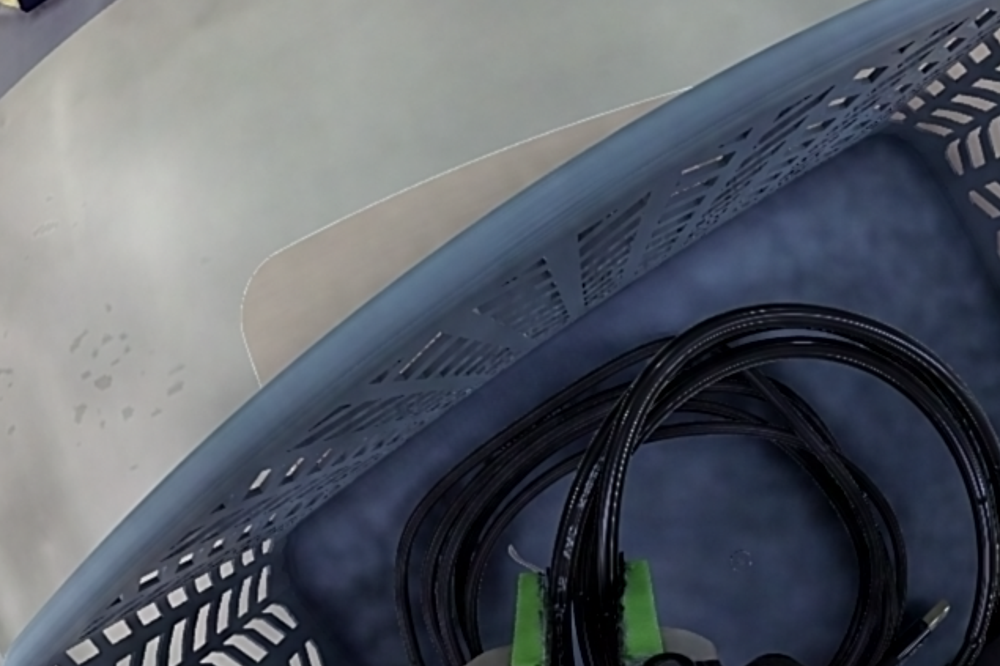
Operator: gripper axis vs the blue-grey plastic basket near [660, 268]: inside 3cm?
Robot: No
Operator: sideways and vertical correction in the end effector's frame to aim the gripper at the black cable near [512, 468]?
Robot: Left by 2.1cm / up by 2.1cm
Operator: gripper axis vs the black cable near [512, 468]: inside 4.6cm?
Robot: Yes
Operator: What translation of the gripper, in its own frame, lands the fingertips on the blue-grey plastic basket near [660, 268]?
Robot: Right by 2.7cm / up by 7.7cm / forward by 6.7cm
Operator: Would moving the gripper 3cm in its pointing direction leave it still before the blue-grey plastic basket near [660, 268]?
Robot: Yes
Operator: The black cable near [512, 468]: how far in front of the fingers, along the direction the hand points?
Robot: 3.6cm
